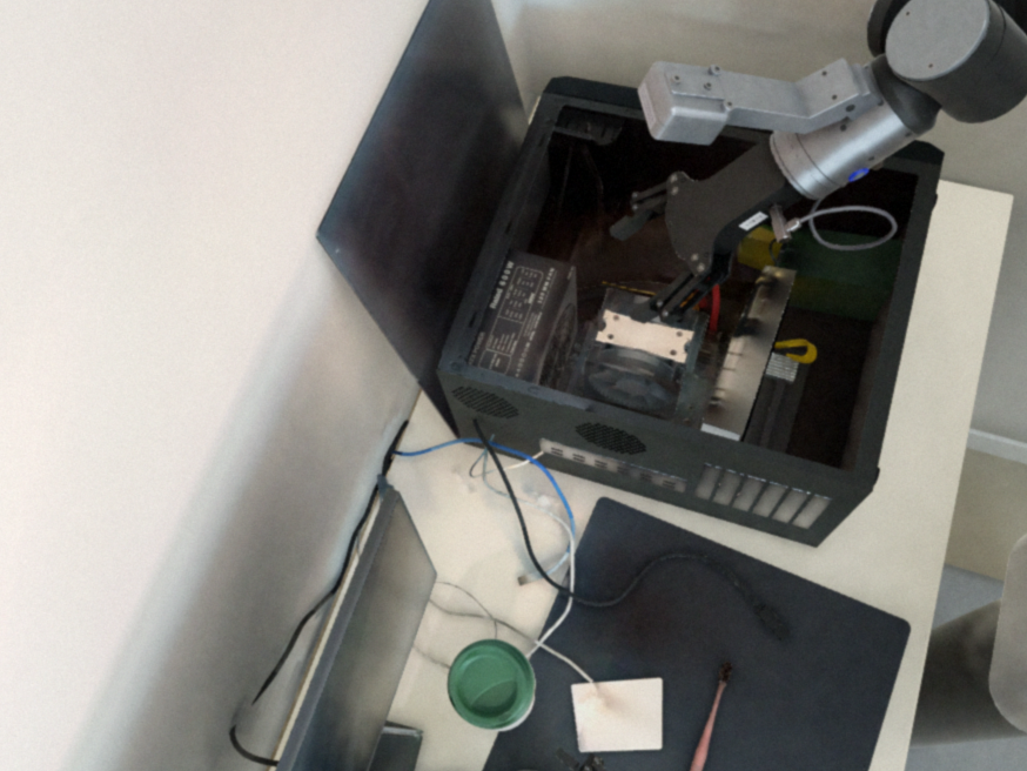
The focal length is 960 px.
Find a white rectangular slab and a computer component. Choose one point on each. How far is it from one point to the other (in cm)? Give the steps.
White rectangular slab: pixel (639, 723), depth: about 96.3 cm
Computer component: pixel (756, 355), depth: about 92.9 cm
Gap in the image plane: about 38.5 cm
Depth gap = 96.3 - 92.9 = 3.4 cm
Total distance = sqrt(gap in the image plane^2 + depth gap^2) = sqrt(38.5^2 + 3.4^2) = 38.6 cm
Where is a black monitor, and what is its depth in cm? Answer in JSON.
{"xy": [383, 621], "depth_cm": 80.4}
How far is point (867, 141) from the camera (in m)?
0.598
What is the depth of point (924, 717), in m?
1.093
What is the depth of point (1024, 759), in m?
1.355
